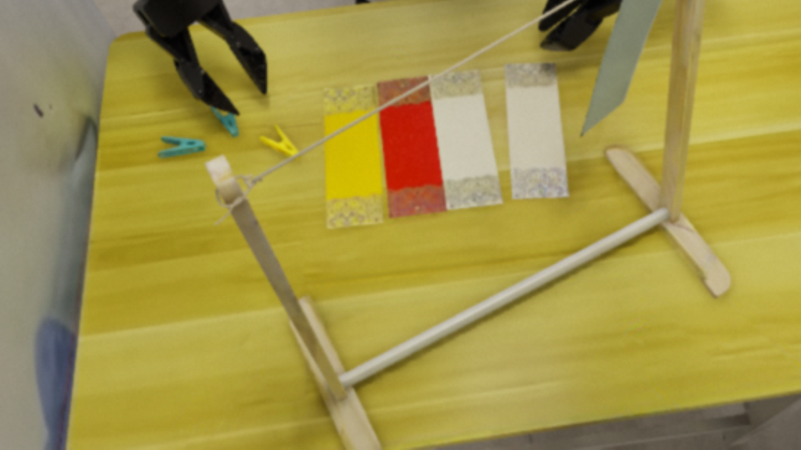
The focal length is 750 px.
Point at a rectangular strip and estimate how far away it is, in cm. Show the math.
Pixel: (540, 178)
Endpoints: (507, 133), (561, 128)
Span in pixels = √((561 − 507)² + (133 − 128)²) = 54 px
Actual span ≈ 6.9 cm
Distance = focal length × actual span ÷ span in pixels = 750 × 6.9 ÷ 54 = 95.8 cm
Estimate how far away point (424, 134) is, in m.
0.96
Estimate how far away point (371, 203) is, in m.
0.92
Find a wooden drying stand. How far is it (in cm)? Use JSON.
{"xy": [675, 131], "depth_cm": 77.2}
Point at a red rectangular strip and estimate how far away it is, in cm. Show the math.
Pixel: (412, 134)
Endpoints: (383, 155), (438, 147)
Span in pixels = √((438 − 383)² + (155 − 147)²) = 56 px
Actual span ≈ 7.1 cm
Distance = focal length × actual span ÷ span in pixels = 750 × 7.1 ÷ 56 = 95.1 cm
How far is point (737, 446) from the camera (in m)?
1.48
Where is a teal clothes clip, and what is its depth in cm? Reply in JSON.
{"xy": [184, 145], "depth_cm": 95.0}
